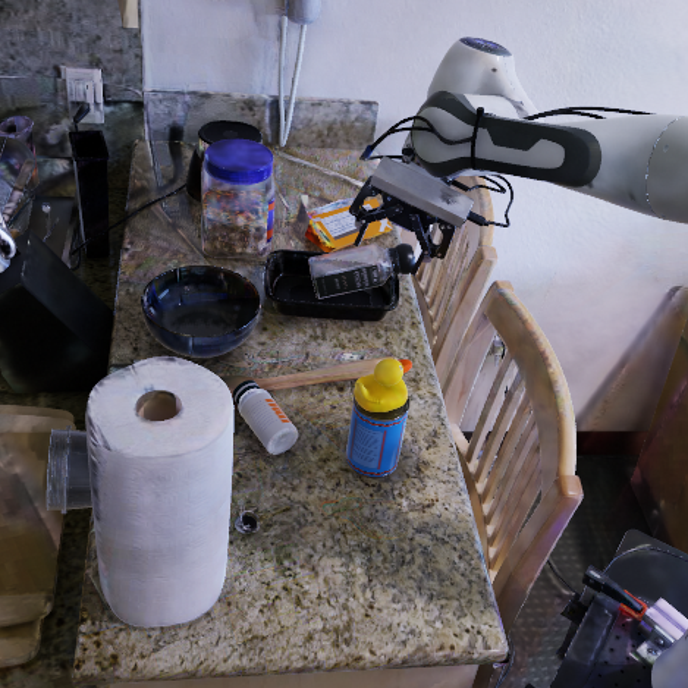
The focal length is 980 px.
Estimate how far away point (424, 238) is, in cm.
136.6
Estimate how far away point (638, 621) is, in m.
1.464
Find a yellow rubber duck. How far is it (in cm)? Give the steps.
Position in the image: (382, 390)
Endpoints: (379, 412), (384, 359)
Apparent size = sqrt((384 - 379)^2 + (412 - 359)^2) = 53 px
Real size: about 6.9 cm
Depth = focal length * real size / apparent size = 980 * 6.9 / 53 = 127.6 cm
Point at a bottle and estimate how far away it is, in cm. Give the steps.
Position in the image: (377, 264)
Endpoints: (312, 278), (391, 261)
Apparent size = sqrt((391 - 312)^2 + (278 - 261)^2) = 81 px
Real size: about 13.3 cm
Depth = focal length * real size / apparent size = 980 * 13.3 / 81 = 160.9 cm
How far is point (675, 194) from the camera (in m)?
0.983
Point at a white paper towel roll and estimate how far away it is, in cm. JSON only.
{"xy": [135, 449], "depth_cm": 94.9}
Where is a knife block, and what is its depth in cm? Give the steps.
Position in the image: (71, 329)
Endpoints: (0, 368), (85, 283)
Apparent size = sqrt((85 - 0)^2 + (368 - 283)^2) = 120 px
Real size: about 19.0 cm
Depth = focal length * real size / apparent size = 980 * 19.0 / 120 = 155.2 cm
